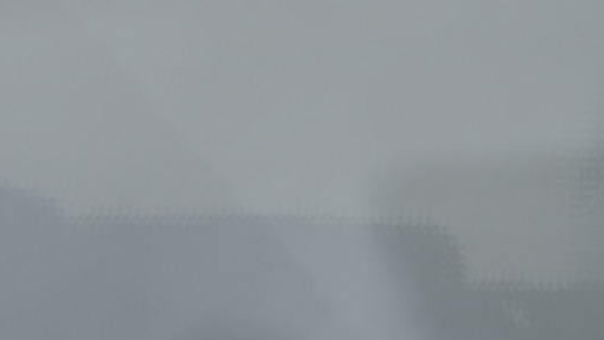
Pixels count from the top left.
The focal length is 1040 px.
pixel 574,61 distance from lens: 0.064 m.
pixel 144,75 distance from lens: 0.065 m.
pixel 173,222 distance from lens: 0.065 m.
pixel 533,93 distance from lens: 0.064 m.
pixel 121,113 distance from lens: 0.065 m.
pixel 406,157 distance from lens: 0.065 m.
